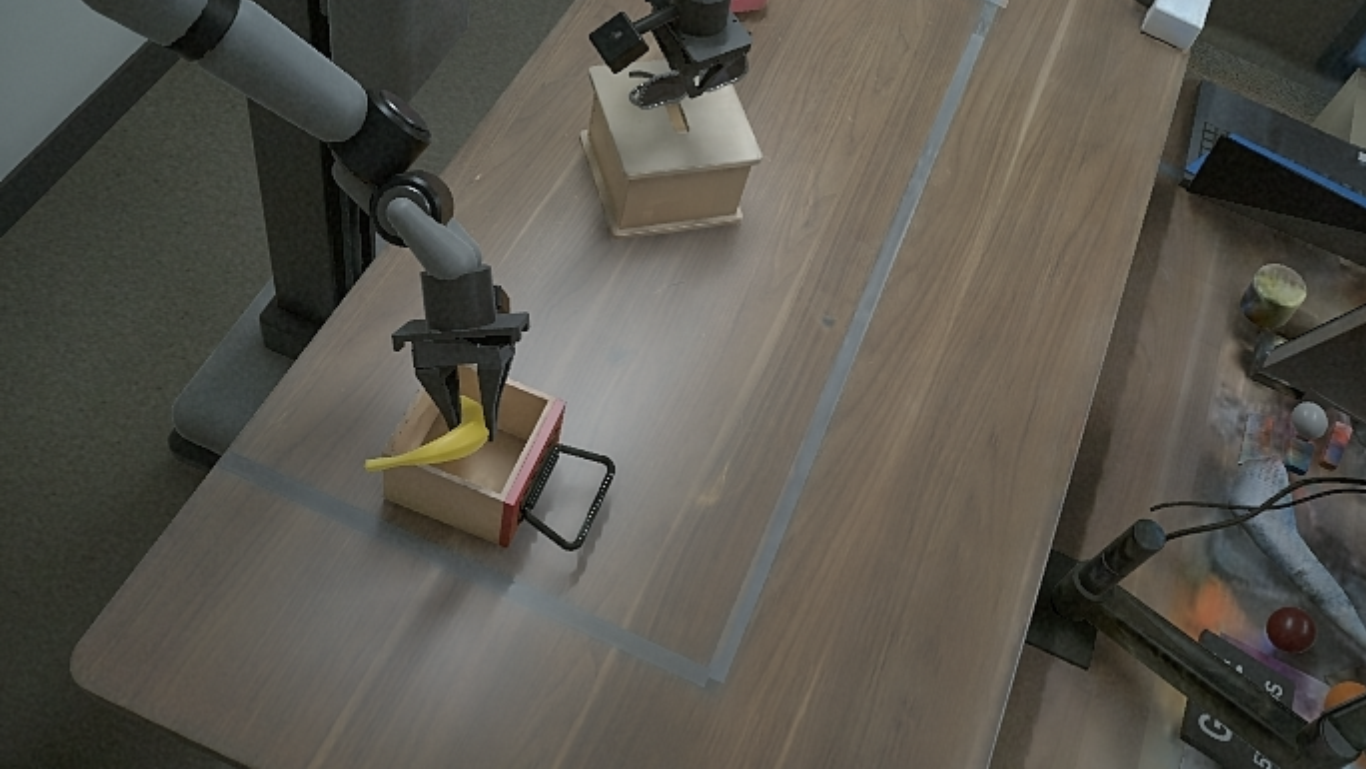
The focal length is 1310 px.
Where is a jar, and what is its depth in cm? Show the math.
Pixel: (1271, 284)
Opposite edges: (1252, 323), (1292, 269)
Size in the image = √((1292 − 1252)² + (323 − 269)²) = 67 px
True size ≈ 8.9 cm
Depth = focal length × true size / size in the image = 1310 × 8.9 / 67 = 174.0 cm
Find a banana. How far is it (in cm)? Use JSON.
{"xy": [476, 430], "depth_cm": 106.9}
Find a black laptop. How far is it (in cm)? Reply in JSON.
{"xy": [1235, 130], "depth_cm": 189.8}
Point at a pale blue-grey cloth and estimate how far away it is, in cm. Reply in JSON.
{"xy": [1309, 580], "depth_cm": 149.3}
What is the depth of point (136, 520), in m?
1.997
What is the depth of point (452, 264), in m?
1.036
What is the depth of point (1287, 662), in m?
1.453
